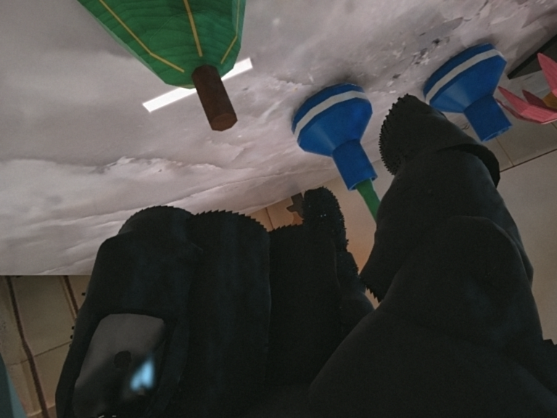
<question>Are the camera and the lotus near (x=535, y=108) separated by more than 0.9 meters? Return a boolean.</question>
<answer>False</answer>
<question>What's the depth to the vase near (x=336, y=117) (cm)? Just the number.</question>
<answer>27.9</answer>
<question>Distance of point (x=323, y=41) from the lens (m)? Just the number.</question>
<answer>0.225</answer>
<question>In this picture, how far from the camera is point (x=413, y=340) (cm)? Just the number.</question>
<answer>3.7</answer>
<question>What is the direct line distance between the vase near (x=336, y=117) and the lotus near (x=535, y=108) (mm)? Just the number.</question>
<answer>260</answer>
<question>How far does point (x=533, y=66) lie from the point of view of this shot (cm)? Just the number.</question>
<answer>43.2</answer>
